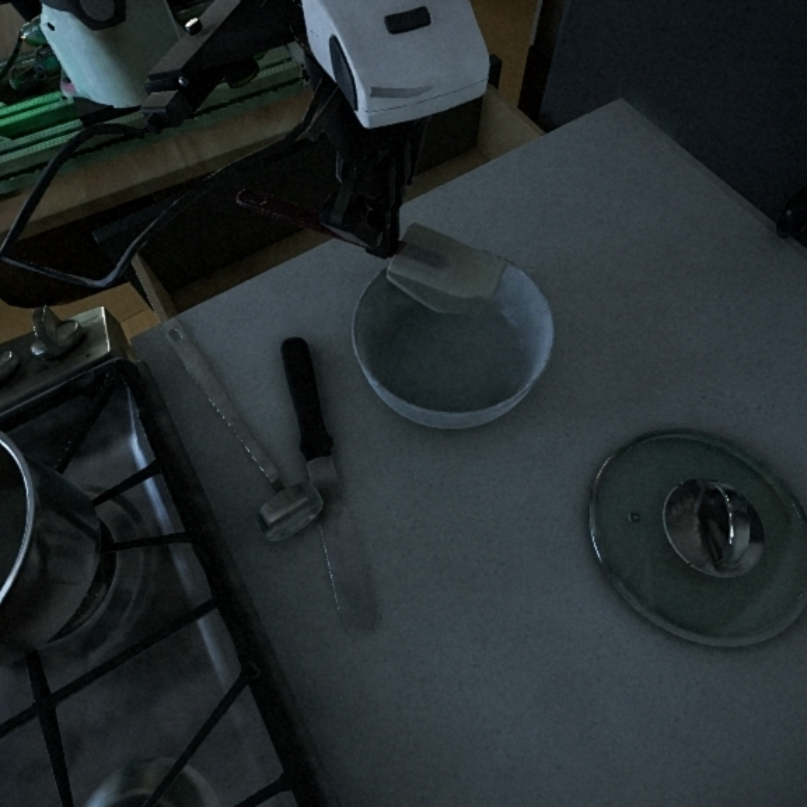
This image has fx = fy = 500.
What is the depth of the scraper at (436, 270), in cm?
42.5
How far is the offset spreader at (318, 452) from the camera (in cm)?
46.1
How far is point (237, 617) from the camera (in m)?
0.398
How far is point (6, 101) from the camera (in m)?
0.737
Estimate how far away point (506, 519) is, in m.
0.440
